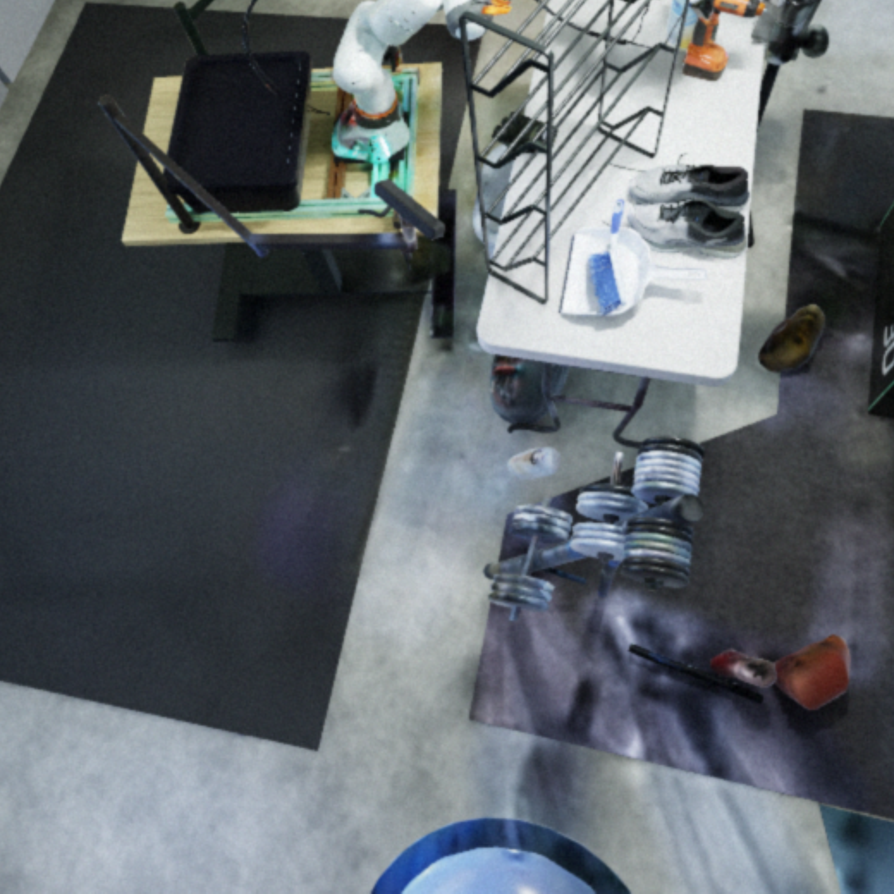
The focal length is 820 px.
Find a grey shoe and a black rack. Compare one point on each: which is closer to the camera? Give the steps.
Grey shoe: at (721, 241), depth ≈ 195.5 cm
Black rack: at (532, 61), depth ≈ 130.9 cm
Comparison: 130.9 < 195.5
Closer: black rack
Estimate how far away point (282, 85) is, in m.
2.318
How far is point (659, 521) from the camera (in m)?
1.556
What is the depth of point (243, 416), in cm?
293.1
